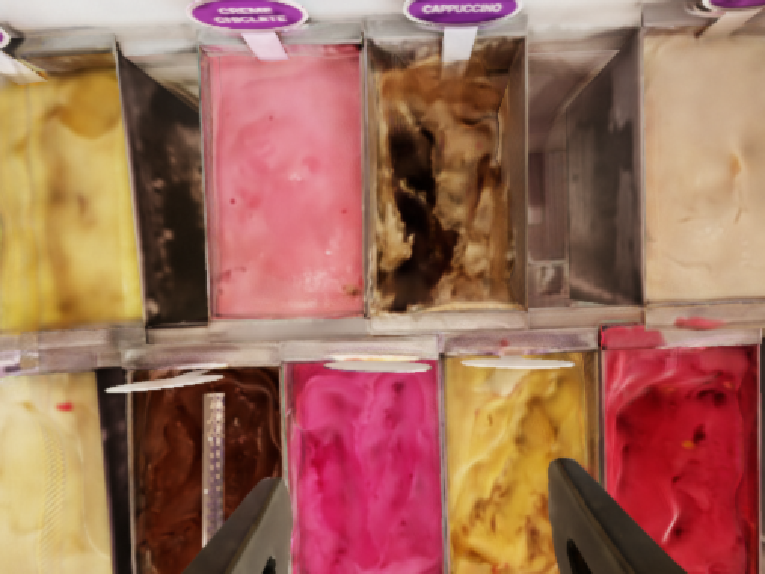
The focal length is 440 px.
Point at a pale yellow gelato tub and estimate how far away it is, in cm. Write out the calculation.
Position in the image: (103, 174)
Opposite edges: (62, 36), (76, 353)
Apparent size = √((76 − 62)² + (353 − 36)²) = 317 px
True size ≈ 22.8 cm
Distance from the camera = focal length × true size / apparent size = 440 × 22.8 / 317 = 31.6 cm
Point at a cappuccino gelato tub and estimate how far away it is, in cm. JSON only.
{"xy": [417, 189], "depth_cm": 47.0}
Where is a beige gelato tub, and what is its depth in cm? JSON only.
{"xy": [734, 77], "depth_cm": 31.2}
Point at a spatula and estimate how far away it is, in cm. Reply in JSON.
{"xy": [210, 416], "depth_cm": 35.2}
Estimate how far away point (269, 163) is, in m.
0.334
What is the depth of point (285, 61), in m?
0.335
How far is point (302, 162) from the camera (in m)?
0.334
